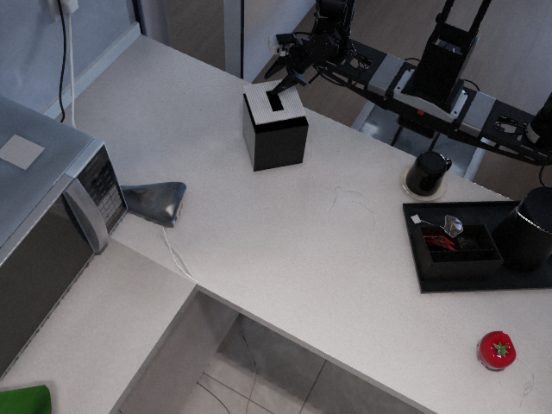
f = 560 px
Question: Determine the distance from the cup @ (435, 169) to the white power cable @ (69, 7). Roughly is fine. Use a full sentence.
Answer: Taking depth into account, the cup @ (435, 169) and the white power cable @ (69, 7) are 0.9 m apart.

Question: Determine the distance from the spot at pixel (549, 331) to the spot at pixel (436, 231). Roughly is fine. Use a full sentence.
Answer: Taking depth into account, the spot at pixel (549, 331) and the spot at pixel (436, 231) are 0.3 m apart.

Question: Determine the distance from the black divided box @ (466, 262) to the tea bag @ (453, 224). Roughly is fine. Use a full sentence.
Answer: Taking depth into account, the black divided box @ (466, 262) and the tea bag @ (453, 224) are 0.1 m apart.

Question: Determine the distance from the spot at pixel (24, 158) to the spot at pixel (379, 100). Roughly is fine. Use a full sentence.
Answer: Taking depth into account, the spot at pixel (24, 158) and the spot at pixel (379, 100) are 1.0 m apart.

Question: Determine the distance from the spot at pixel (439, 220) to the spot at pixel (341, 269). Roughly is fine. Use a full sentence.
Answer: Taking depth into account, the spot at pixel (439, 220) and the spot at pixel (341, 269) are 0.3 m apart.

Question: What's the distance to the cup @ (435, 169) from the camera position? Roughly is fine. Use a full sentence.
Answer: Along the camera's viewing axis, the cup @ (435, 169) is 1.3 m out.

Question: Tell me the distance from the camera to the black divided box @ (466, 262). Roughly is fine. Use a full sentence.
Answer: The distance from the camera to the black divided box @ (466, 262) is 1.2 m.

